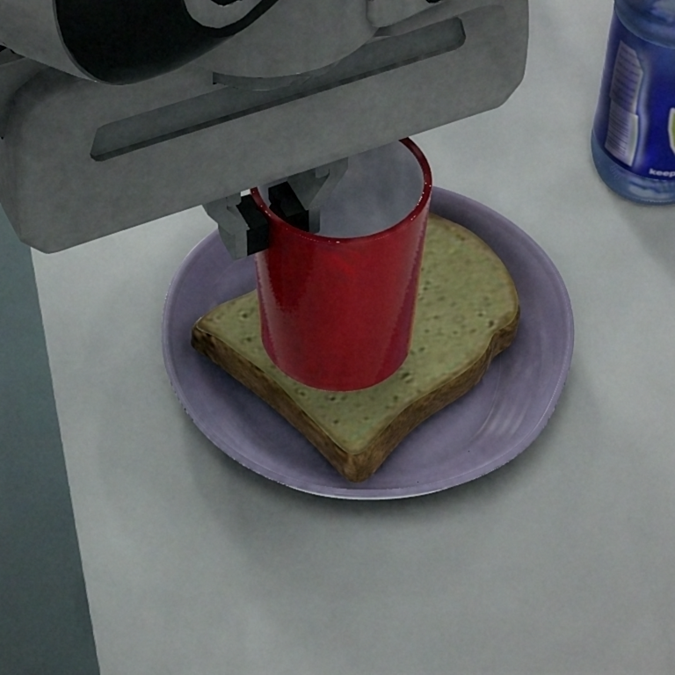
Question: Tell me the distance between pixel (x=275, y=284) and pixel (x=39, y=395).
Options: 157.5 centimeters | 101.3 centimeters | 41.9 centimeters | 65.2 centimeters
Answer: 101.3 centimeters

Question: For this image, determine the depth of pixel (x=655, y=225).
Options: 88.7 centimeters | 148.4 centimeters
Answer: 88.7 centimeters

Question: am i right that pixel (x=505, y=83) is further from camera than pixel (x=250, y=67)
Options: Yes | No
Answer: Yes

